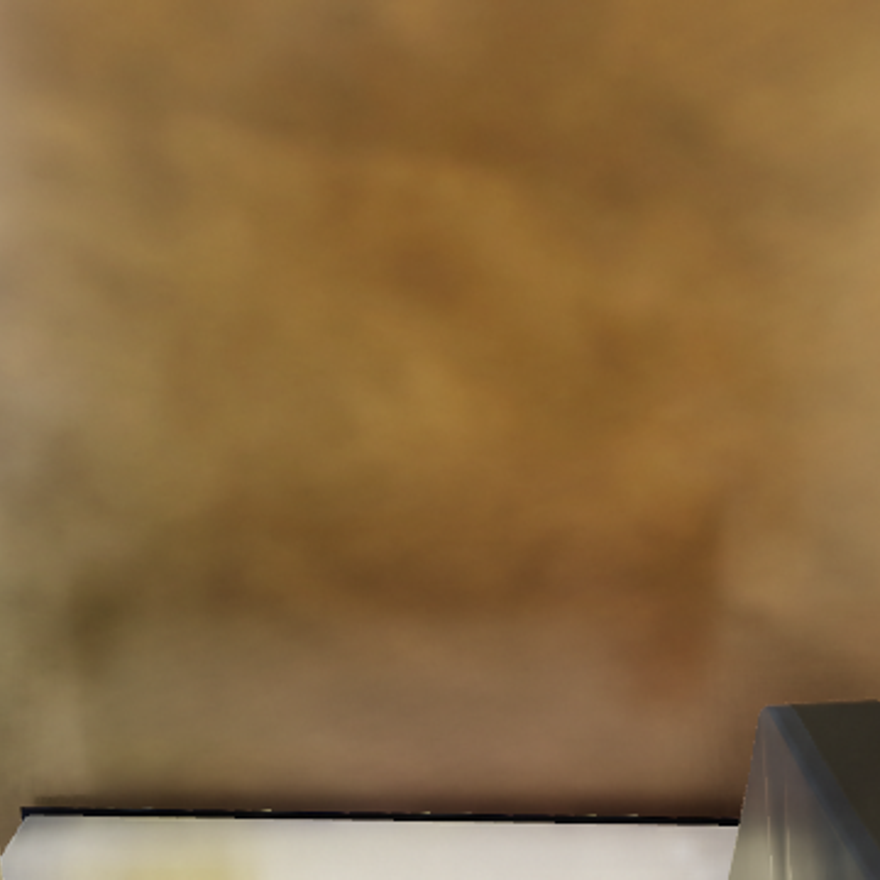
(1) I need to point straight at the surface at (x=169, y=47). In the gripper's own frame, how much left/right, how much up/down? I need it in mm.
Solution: The sideways and vertical offset from the gripper's axis to the surface at (x=169, y=47) is 13 mm to the left and 50 mm up.
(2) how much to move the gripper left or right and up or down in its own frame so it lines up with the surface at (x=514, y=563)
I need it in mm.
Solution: Move the gripper 12 mm to the right and 11 mm up.
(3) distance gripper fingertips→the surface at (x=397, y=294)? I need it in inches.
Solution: I'd put it at 1.4 in.
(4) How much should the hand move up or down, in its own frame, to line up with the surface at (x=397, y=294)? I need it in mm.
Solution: In the tool frame, the vertical correction needed to align with the surface at (x=397, y=294) is 33 mm up.
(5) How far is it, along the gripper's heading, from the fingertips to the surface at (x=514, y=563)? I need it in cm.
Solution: 1.1 cm along the approach axis.
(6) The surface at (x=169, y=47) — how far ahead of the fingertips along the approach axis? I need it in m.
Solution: Roughly 0.012 m ahead of the tips.
